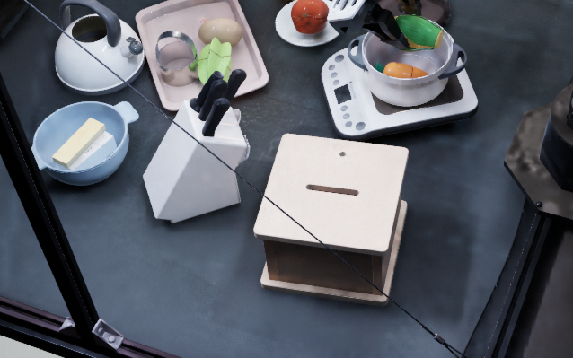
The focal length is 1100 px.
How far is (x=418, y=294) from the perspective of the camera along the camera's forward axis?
4.141 feet

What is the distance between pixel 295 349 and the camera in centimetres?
123.0

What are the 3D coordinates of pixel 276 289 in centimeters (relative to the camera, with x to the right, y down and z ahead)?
(-1.2, 12.8, 127.6)

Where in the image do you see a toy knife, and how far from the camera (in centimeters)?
(224, 102), 123.5 centimeters

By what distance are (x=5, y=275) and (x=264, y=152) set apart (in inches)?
14.01

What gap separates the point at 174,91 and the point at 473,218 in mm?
447

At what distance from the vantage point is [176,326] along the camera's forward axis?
1263 mm

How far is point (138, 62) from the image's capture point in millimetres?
1516

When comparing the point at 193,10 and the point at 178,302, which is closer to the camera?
the point at 178,302

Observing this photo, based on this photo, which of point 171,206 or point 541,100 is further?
point 541,100

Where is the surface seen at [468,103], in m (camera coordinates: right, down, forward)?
(0.230, -0.096, 1.397)

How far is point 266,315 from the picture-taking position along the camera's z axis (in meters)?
1.262

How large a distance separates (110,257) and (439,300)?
39.8cm

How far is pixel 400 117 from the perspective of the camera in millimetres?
1392

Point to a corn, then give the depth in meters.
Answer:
(432, 35), 1.352 meters

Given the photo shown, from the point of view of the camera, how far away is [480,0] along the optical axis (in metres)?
1.565

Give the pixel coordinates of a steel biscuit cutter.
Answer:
[174,49]

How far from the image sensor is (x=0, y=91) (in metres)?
0.939

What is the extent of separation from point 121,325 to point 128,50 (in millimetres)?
398

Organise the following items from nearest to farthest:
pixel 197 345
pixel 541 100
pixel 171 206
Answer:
pixel 197 345
pixel 171 206
pixel 541 100
